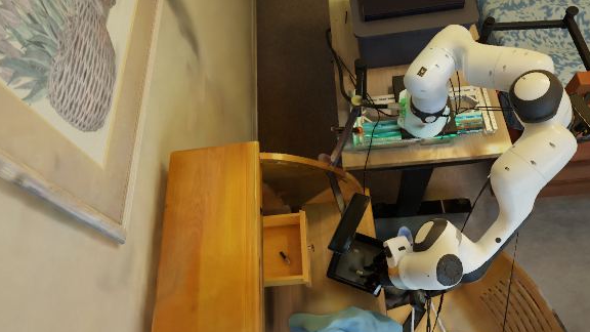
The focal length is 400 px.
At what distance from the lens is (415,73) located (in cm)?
112.0

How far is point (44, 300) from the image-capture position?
662 millimetres

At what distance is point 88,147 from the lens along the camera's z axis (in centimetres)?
79.3

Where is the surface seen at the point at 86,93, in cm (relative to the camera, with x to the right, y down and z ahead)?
(-42.3, -14.6, 80.5)

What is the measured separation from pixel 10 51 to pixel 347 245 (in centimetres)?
78.5

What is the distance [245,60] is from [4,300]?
2120mm

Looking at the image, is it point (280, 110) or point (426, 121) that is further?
point (280, 110)

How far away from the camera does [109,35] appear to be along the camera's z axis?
915 millimetres

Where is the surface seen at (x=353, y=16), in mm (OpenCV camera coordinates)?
(226, -572, 1538)

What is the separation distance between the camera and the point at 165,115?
1.227 metres

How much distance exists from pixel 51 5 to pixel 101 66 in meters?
0.163

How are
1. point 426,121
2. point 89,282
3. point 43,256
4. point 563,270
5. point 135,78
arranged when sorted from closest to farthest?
point 43,256
point 89,282
point 135,78
point 426,121
point 563,270

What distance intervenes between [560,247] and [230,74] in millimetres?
1874

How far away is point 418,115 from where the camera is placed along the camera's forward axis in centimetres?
135.3

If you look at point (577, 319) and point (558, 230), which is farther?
point (558, 230)

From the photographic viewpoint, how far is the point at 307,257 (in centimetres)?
112.4

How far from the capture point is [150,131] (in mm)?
1113

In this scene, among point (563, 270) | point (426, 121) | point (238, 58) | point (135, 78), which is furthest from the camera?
point (238, 58)

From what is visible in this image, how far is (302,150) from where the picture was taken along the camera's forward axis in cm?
244.3

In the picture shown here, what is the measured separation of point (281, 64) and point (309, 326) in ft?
6.515

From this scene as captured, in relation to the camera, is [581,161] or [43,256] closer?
[43,256]

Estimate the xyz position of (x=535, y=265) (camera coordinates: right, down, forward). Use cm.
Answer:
(117.0, 48.7, 196.2)

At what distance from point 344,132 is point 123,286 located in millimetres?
771
